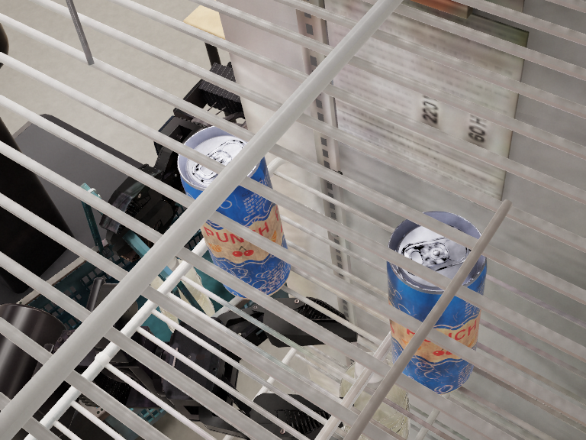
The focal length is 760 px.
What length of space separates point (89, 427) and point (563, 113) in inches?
41.23

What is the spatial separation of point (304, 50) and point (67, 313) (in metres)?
0.617

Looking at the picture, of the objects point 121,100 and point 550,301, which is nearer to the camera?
point 550,301

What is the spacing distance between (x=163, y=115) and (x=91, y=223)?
105.0 centimetres

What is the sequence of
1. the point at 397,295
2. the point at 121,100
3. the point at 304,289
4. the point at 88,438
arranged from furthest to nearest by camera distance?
1. the point at 121,100
2. the point at 88,438
3. the point at 304,289
4. the point at 397,295

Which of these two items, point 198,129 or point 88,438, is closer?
point 198,129

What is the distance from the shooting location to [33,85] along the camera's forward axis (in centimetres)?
208.0

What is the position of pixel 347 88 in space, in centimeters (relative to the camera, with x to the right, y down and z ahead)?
(3.8, -9.1, 52.8)

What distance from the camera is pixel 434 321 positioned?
0.706ft

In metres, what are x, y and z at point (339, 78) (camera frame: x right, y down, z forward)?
(0.032, -0.098, 0.525)

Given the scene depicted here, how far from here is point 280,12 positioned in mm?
514

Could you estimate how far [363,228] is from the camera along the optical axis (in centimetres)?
66.5

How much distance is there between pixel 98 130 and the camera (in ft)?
6.388

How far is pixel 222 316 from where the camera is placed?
0.716 metres

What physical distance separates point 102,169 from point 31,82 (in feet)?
2.330

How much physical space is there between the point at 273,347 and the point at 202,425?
20.4 centimetres

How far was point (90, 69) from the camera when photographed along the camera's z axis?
2089 mm

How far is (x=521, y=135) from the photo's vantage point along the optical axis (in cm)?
45.9

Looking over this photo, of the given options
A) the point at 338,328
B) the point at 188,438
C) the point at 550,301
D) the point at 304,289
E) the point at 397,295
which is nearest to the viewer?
the point at 397,295

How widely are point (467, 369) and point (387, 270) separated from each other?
0.350 feet

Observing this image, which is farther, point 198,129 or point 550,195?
point 198,129

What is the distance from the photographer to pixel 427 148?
522mm

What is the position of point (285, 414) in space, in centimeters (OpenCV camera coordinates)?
(-0.6, 16.3, 63.8)
